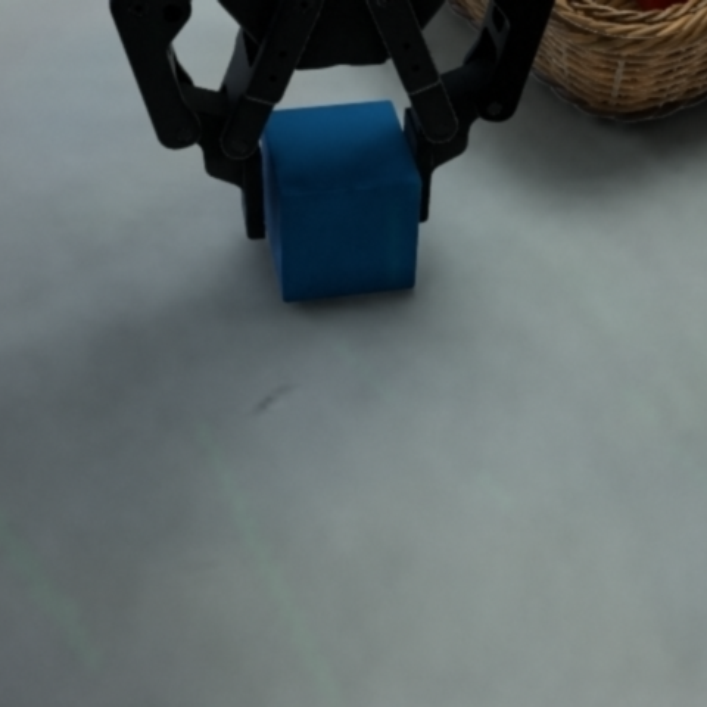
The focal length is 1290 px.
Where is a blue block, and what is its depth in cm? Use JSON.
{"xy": [317, 198], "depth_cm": 43.1}
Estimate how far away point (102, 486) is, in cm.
40.1
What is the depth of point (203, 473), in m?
0.41
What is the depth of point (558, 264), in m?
0.48
